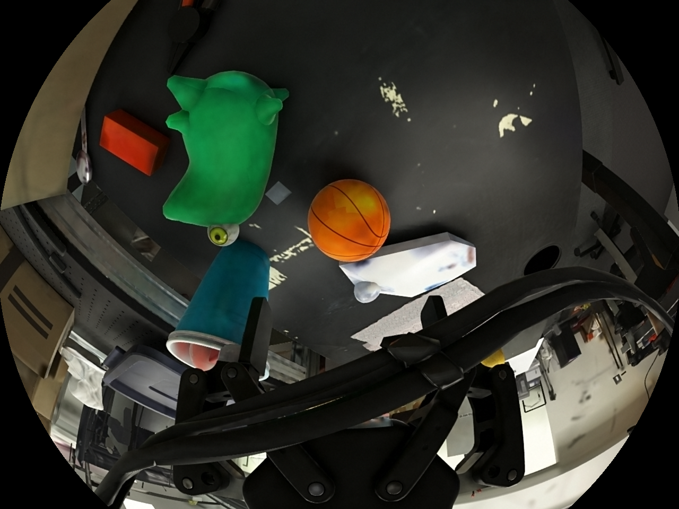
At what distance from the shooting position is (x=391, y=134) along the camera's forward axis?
16.2 cm

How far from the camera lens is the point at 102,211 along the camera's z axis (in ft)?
3.256

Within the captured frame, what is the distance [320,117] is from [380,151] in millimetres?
54

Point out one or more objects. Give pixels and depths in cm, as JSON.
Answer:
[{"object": "green toy", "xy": [214, 194], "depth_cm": 13.1}, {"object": "orange block", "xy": [117, 125], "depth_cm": 11.5}, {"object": "dark blue plastic bin lid", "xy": [137, 383], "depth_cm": 27.4}, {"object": "orange toy basketball", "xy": [333, 227], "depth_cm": 15.2}, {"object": "pliers", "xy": [184, 36], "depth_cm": 8.5}]

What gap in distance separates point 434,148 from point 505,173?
0.267 ft

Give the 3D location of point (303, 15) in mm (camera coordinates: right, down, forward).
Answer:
(-24, -159, 97)

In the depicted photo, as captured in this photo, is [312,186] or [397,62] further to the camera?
[312,186]

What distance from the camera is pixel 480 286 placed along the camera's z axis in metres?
0.294

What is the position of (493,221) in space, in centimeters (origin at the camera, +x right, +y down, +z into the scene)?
(16.6, -3.6, 21.6)

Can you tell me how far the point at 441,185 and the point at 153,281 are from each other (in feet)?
1.196

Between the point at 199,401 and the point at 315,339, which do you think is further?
the point at 315,339

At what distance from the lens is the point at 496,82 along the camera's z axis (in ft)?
0.394

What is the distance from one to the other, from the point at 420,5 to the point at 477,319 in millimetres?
190

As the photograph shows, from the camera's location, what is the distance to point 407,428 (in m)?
0.071

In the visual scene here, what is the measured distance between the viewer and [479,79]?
0.400 ft

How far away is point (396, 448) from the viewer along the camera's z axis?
0.211ft

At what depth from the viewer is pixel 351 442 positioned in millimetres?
67

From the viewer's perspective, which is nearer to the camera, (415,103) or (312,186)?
(415,103)
